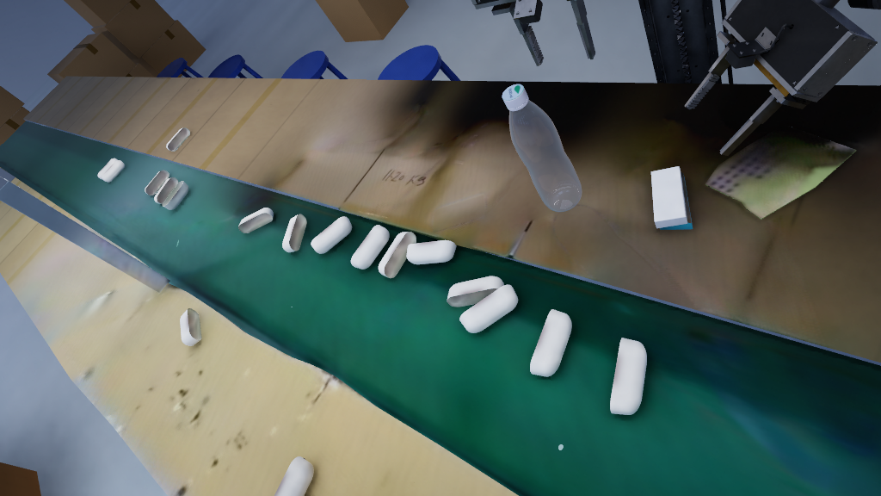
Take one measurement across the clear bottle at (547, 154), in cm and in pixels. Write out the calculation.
Physical size: about 6.9 cm
Edges: (525, 166), (563, 147)
Apparent size = sqrt((563 - 525)^2 + (166 - 147)^2) = 42 px
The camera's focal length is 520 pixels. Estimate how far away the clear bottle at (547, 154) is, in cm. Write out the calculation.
Distance from the camera = focal length * physical size / apparent size = 520 * 6.9 / 42 = 85.4 cm
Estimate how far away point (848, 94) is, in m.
0.82
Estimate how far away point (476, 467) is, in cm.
79.4
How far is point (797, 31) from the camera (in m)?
0.59
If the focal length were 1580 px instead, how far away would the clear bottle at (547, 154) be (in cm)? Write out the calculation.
Distance from the camera = focal length * physical size / apparent size = 1580 * 6.9 / 42 = 259.6 cm
